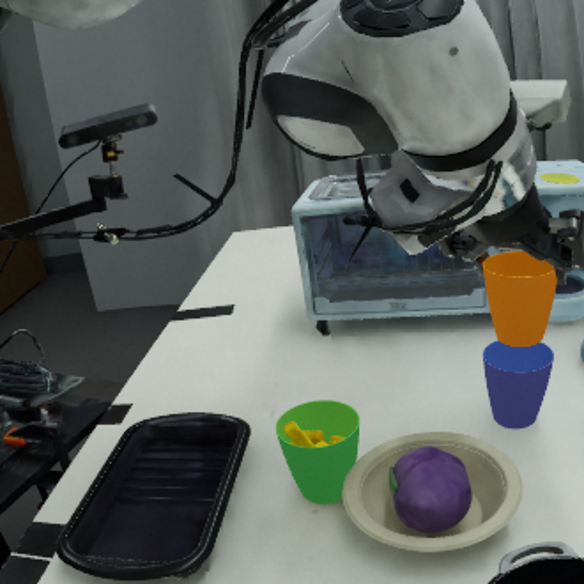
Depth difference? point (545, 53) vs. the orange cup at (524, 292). 1.014 metres
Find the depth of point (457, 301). 0.792 metres
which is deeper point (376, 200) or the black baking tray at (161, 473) the black baking tray at (161, 473)
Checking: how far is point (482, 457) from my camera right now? 0.505 metres
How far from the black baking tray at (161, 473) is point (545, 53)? 1.589 metres
